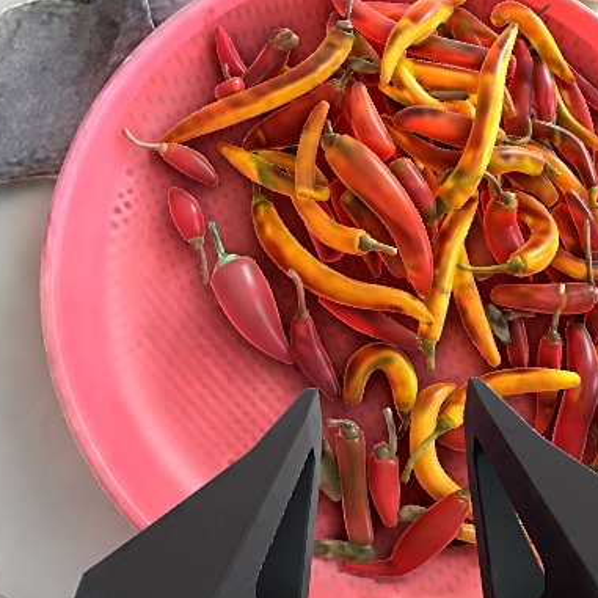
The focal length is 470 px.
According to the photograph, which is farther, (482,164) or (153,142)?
(153,142)

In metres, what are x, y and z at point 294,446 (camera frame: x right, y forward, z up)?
(-0.002, 0.086, -0.028)

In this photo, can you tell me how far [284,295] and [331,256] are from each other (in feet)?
0.100

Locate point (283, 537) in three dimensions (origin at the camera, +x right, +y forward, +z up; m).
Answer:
(-0.006, 0.096, -0.053)

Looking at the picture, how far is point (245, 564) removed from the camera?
0.188 feet

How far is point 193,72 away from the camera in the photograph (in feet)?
0.761

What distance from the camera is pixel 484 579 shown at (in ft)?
0.277

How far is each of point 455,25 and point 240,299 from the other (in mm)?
186

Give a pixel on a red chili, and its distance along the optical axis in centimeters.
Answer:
[248, 314], 20.6 centimeters

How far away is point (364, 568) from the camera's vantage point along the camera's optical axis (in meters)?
0.194

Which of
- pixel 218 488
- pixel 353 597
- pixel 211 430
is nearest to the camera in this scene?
pixel 218 488

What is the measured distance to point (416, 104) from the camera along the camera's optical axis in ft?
0.679

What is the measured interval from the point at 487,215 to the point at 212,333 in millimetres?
145

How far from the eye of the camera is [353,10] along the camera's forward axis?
0.214 meters

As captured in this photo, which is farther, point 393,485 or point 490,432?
point 393,485

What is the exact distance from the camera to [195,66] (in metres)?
0.231

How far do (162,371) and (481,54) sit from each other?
0.225 metres

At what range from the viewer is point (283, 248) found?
21.3 cm
